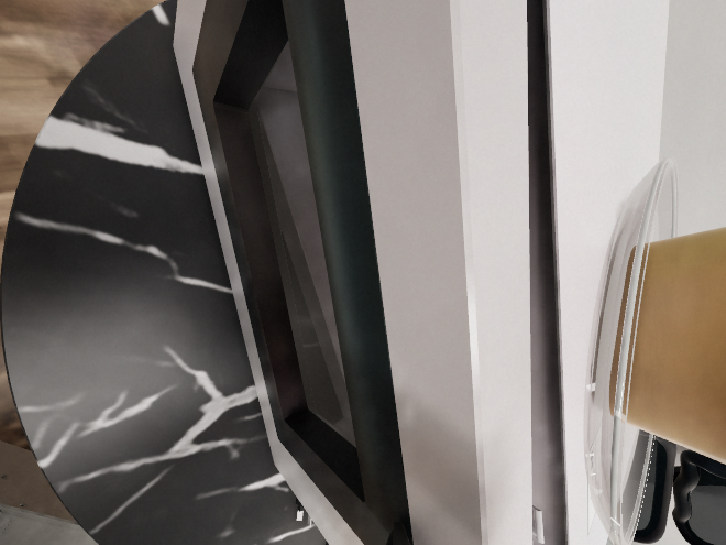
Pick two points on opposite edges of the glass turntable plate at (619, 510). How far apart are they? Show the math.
Real span ~ 17.0 cm
Edges: (606, 532), (645, 175)
Apparent span = sqrt((645 - 606)**2 + (532 - 175)**2) = 359 px
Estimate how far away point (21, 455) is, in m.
0.552
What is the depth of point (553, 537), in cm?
14.8
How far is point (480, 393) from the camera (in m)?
0.065
